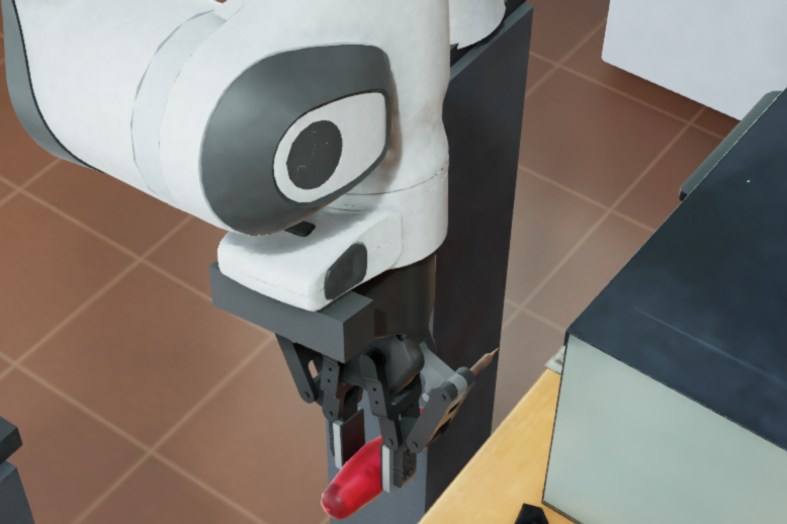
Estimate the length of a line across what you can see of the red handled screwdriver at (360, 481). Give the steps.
True size ~ 2.8 cm
Endpoints: (344, 464), (376, 497)
Size in pixels = sqrt((376 - 344)**2 + (497 - 464)**2) = 46 px
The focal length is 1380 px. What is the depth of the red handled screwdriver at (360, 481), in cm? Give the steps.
Depth = focal length * true size / size in pixels = 1380 * 2.8 / 46 = 84.0 cm
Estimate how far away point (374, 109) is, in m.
0.631
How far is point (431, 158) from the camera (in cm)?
70.0
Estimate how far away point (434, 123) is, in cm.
69.6
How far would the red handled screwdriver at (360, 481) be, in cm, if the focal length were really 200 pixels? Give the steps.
Depth = focal length * true size / size in pixels = 200 * 2.8 / 46 = 12.2 cm
